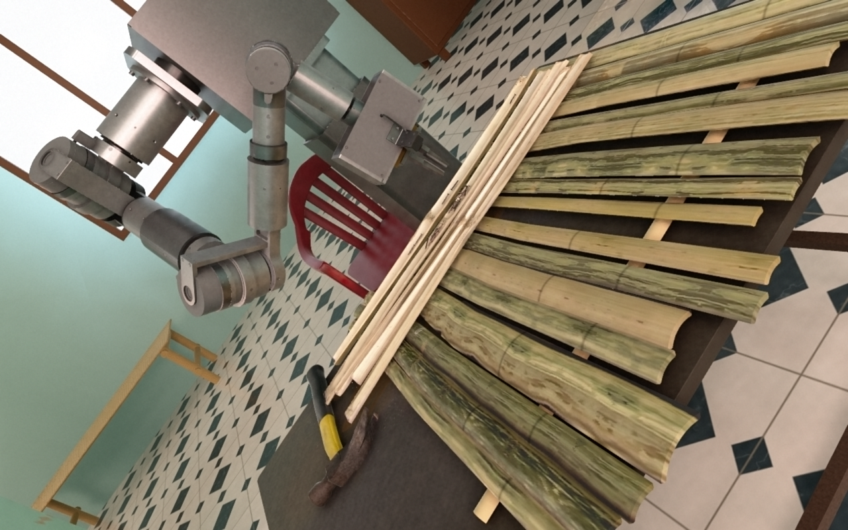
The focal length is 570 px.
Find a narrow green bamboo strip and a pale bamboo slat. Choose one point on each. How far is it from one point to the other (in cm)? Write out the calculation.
Narrow green bamboo strip: pixel (576, 205), depth: about 67.0 cm
Pale bamboo slat: pixel (342, 371), depth: about 88.6 cm
Difference in the image plane: about 38.7 cm
Depth difference = 88.6 - 67.0 = 21.6 cm
Distance = sqrt(difference in the image plane^2 + depth difference^2) = sqrt(38.7^2 + 21.6^2) = 44.3 cm
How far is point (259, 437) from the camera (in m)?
2.491
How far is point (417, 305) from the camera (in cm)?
81.3
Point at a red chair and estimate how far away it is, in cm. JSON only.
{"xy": [377, 254], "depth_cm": 186.7}
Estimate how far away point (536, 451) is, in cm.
49.7
